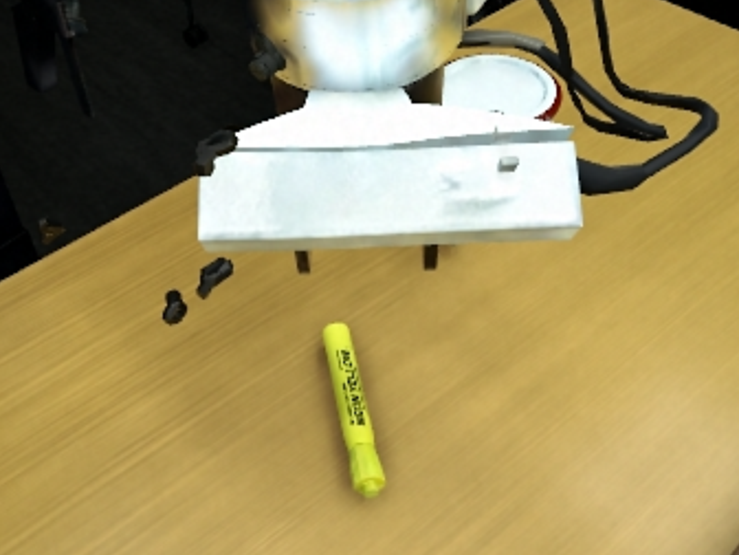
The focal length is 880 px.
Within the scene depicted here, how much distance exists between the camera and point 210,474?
51.2cm

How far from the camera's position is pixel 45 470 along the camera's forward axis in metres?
0.512

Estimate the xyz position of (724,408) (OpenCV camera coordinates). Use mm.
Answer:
(209, 77, 548)

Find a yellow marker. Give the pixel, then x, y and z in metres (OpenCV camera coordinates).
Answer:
(342,351), at (-0.018, 0.046, 0.553)

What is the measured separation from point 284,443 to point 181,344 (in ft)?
0.347

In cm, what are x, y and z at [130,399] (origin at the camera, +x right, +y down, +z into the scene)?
(-15.2, 7.8, 54.7)

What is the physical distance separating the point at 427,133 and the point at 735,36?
61.8 cm

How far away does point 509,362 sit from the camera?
570 mm

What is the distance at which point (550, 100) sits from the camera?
60.6 centimetres

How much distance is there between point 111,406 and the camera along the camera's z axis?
544mm

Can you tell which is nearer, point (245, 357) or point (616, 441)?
point (616, 441)

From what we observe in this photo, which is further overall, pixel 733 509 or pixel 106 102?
pixel 106 102

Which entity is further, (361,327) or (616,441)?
(361,327)

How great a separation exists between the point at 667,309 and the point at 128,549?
1.227 ft

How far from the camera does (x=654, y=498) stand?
506mm

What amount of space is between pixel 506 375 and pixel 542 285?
0.274ft

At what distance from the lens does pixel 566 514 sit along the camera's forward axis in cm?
49.9

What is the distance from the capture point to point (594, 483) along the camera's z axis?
51.2 centimetres
